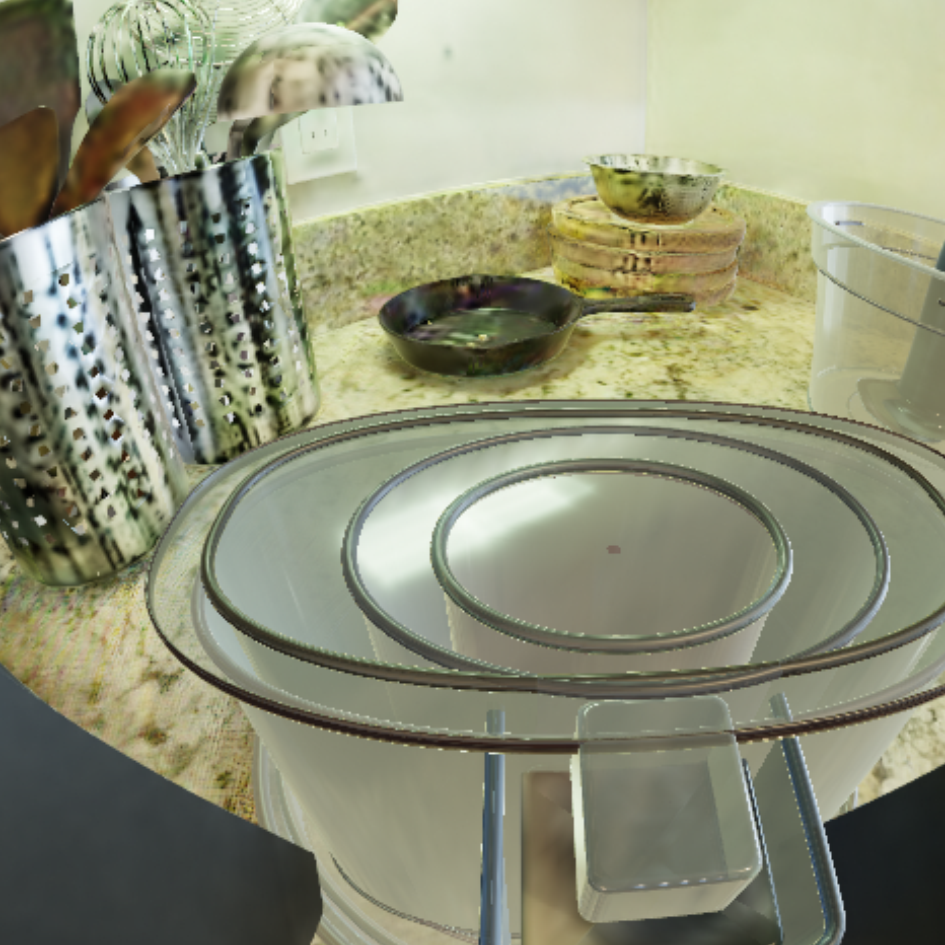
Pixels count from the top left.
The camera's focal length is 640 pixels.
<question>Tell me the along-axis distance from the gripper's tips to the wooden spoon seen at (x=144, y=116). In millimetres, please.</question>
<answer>156</answer>
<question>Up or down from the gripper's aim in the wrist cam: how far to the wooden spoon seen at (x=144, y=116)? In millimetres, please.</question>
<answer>up 225</answer>
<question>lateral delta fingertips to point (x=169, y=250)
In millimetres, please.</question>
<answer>left 181</answer>
